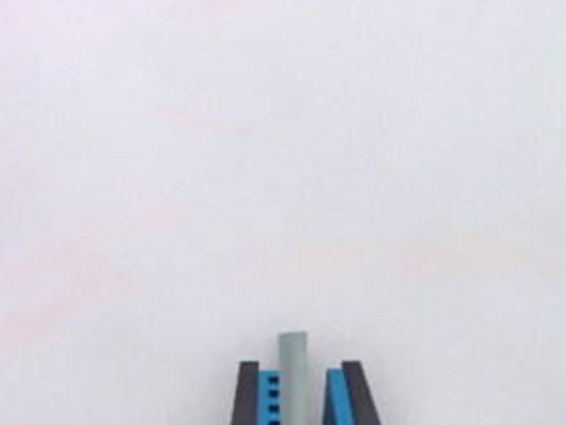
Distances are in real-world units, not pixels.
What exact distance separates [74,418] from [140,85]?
0.347ft

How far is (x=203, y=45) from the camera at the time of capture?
0.17 m

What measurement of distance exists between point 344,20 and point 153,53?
0.07m

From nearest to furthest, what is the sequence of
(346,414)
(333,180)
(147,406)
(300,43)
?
(346,414), (147,406), (333,180), (300,43)

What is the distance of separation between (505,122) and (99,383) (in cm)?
14.8

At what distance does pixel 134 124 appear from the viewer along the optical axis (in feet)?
0.49

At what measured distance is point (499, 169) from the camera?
0.493 feet

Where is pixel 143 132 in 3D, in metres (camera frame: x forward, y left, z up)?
(0.149, 0.041, 0.025)

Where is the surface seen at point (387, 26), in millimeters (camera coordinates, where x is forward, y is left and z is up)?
(186, -40, 72)

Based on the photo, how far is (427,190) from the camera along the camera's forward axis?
142 mm

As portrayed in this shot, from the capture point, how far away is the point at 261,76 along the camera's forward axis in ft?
0.54

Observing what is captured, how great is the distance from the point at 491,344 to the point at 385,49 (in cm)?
11.0

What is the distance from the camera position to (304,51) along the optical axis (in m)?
0.17

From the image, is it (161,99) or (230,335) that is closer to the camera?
(230,335)

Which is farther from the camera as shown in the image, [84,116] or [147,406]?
[84,116]

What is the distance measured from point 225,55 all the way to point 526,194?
10.8 centimetres

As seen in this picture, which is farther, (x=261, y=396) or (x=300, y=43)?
(x=300, y=43)

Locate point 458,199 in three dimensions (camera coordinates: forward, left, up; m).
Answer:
(0.142, -0.051, 0.004)

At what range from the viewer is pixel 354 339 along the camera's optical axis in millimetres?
117

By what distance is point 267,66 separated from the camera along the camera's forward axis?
16.8 centimetres

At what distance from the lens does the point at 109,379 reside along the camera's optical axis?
10.7 centimetres

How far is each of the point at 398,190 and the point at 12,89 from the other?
0.440 ft

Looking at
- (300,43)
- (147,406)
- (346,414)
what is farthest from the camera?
(300,43)
